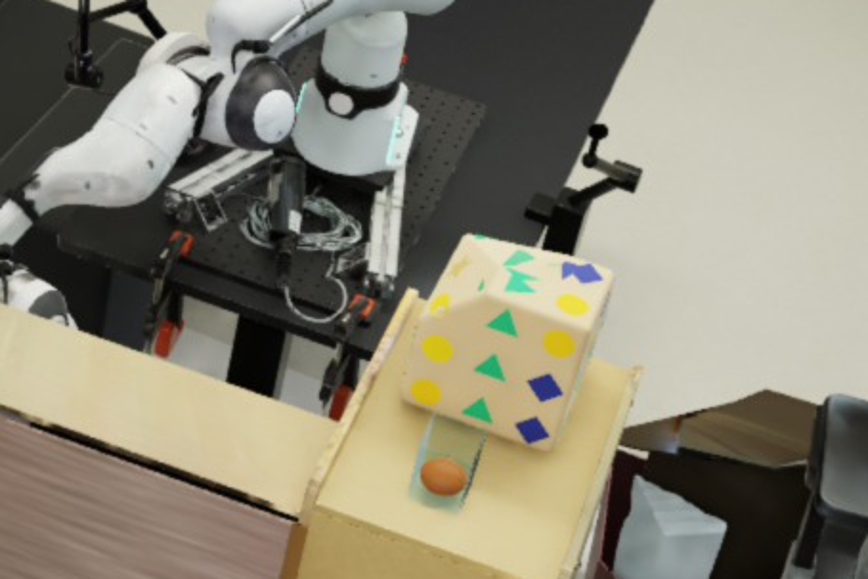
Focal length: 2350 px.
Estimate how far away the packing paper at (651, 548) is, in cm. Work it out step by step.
Physical size ≈ 13.9 cm
Edge pixels: (619, 537), (710, 570)
Size in the image = √((710 - 619)² + (570 - 537)²) = 97 px
Distance = focal length × physical size / size in the image = 2350 × 13.9 / 97 = 336.8 cm
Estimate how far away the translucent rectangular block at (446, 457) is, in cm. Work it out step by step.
Physical size ≈ 9.5 cm
Edge pixels: (430, 508), (459, 420)
Size in the image = √((459 - 430)² + (508 - 420)²) = 93 px
Distance = focal length × physical size / size in the image = 2350 × 9.5 / 93 = 240.1 cm
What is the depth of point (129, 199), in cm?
294.4
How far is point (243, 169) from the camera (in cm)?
330.8
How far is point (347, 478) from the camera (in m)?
2.45
